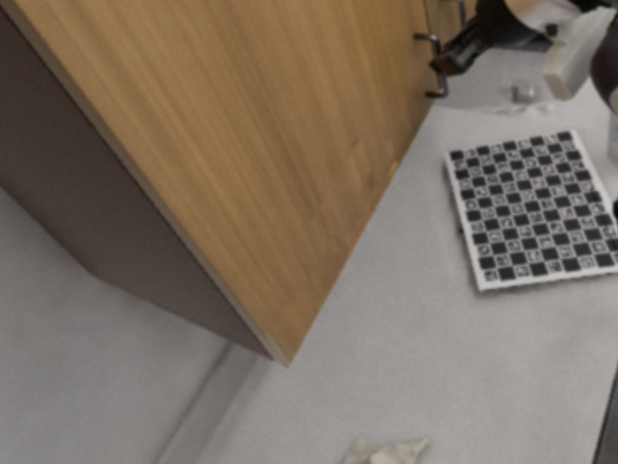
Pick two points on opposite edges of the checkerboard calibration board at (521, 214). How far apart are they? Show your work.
True span ≈ 29.8 cm
Opposite edges: (462, 225), (609, 199)
Span in pixels = √((609 - 462)² + (225 - 199)²) = 149 px
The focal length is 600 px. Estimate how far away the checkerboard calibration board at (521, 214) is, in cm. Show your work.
Depth = focal length × true span / span in pixels = 600 × 29.8 / 149 = 120.0 cm
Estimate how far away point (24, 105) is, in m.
0.450
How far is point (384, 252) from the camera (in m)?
1.319
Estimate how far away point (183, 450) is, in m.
1.097
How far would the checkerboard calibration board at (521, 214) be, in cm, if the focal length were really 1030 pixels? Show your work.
Depth = focal length × true span / span in pixels = 1030 × 29.8 / 149 = 206.0 cm
